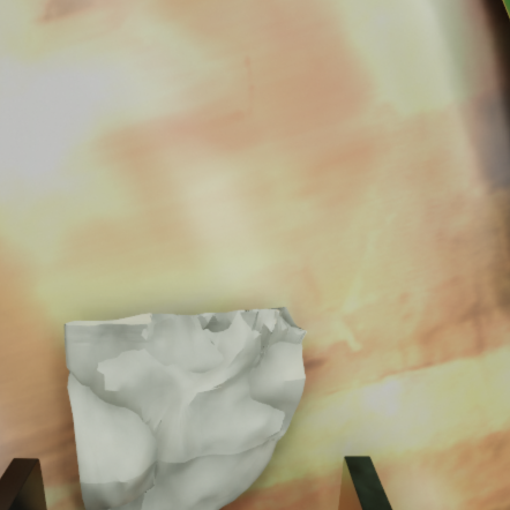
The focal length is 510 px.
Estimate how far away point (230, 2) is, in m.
0.156
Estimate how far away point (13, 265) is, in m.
0.164
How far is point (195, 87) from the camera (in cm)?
15.8
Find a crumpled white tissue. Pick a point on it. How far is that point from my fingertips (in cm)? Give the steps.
Where the fingertips would meet: pixel (195, 455), depth ≈ 16.1 cm
Crumpled white tissue: pixel (186, 407), depth ≈ 14.7 cm
Ahead = object depth - fingertip depth = 14.7 - 16.1 = -1.4 cm
Right of the fingertips ≈ -0.2 cm
Down from the fingertips ≈ -1.7 cm
Straight-line distance = √(ahead² + right² + down²) = √((-1.4)² + (-0.2)² + (-1.7)²) = 2.2 cm
